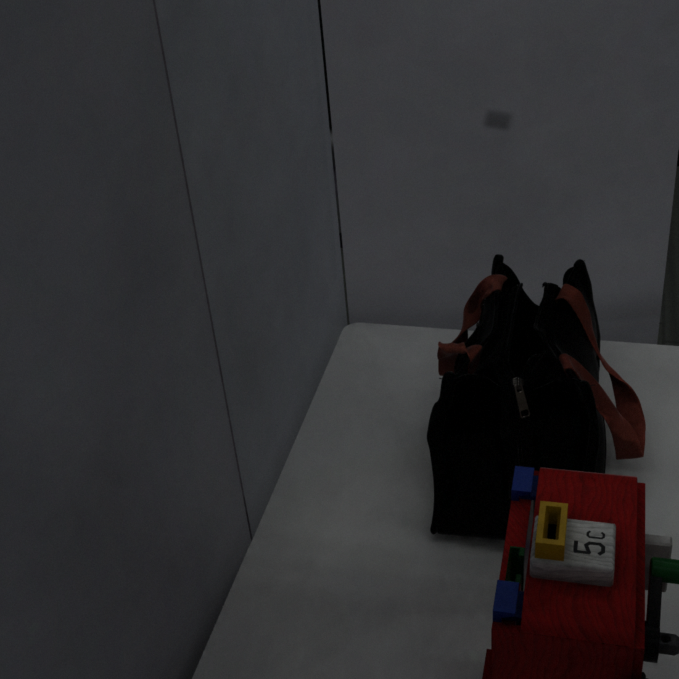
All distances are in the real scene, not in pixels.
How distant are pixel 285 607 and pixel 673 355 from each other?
0.57 m

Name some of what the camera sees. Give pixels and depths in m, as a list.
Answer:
- black bag (492, 423): 0.945 m

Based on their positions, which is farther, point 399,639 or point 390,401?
point 390,401

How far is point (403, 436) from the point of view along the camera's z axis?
1.16 meters

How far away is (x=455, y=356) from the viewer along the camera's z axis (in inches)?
41.66

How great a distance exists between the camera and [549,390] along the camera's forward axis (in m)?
0.94

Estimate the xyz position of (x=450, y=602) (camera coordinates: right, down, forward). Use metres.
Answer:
(0.102, 0.242, 0.966)

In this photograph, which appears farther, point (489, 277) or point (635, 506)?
point (489, 277)

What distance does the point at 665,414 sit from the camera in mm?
1157

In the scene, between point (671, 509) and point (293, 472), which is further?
point (293, 472)

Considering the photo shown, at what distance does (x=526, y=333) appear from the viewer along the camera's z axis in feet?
3.63

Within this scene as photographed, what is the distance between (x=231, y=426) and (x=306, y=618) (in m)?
0.19

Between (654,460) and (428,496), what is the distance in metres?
0.24

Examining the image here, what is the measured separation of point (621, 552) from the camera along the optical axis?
26.89 inches

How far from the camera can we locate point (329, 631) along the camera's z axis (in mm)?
950

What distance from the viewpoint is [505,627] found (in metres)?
0.66

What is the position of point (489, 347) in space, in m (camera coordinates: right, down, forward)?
(0.143, 0.008, 1.003)

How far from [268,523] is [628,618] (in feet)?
1.62
